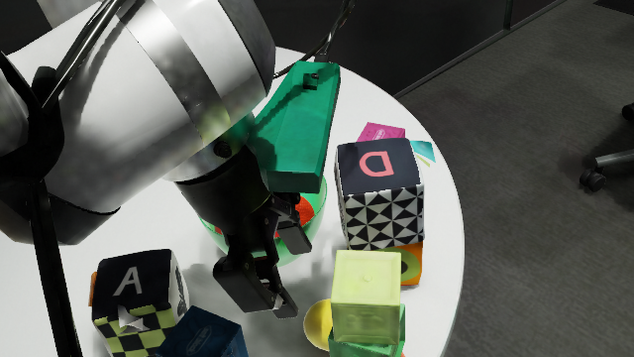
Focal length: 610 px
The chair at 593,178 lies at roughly 70 inches from the camera.
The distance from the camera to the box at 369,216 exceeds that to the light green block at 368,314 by 4 inches.
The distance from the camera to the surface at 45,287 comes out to 10 inches.
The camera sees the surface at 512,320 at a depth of 59 inches.
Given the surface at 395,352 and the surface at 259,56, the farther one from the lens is the surface at 395,352.
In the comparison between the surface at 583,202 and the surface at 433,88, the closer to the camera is the surface at 583,202.
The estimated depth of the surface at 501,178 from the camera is 74 inches.
